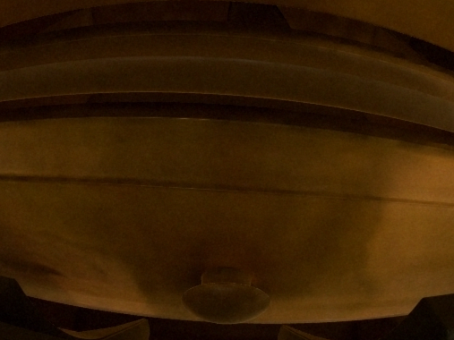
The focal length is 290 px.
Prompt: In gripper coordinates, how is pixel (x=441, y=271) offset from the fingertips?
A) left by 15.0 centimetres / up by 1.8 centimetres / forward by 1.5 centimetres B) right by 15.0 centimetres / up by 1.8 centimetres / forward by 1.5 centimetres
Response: B)

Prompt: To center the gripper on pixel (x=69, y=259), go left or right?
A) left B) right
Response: A)

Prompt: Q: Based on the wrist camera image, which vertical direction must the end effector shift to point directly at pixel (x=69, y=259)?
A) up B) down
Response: A)

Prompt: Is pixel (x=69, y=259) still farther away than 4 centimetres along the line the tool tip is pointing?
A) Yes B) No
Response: B)

